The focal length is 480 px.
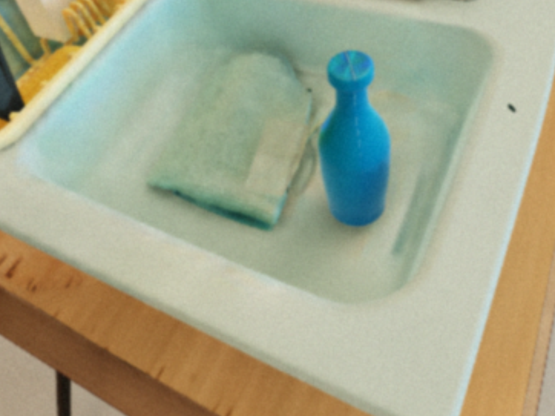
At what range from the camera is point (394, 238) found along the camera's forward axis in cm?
25.2

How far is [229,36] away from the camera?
0.33 m

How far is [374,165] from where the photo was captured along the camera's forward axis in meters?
0.21

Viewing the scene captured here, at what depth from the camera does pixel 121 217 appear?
21.4 cm

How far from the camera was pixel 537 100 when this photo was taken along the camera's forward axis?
211 mm

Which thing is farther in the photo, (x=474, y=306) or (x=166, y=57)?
(x=166, y=57)

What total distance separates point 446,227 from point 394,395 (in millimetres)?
64

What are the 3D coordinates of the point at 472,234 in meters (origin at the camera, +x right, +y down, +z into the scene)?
(0.073, 0.009, 0.185)

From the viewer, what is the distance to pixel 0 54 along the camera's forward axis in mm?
247

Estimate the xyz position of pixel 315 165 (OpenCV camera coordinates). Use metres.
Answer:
(0.022, -0.026, 0.285)

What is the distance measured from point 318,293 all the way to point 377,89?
13.9 cm

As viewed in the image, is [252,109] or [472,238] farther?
[252,109]

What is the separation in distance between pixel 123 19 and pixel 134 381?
0.21 metres

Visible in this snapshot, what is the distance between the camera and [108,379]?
0.28 metres

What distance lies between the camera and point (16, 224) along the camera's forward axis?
0.22 meters

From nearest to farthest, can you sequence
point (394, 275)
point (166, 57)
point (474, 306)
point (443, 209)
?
point (474, 306) → point (443, 209) → point (394, 275) → point (166, 57)

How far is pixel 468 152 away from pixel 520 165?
0.02 meters
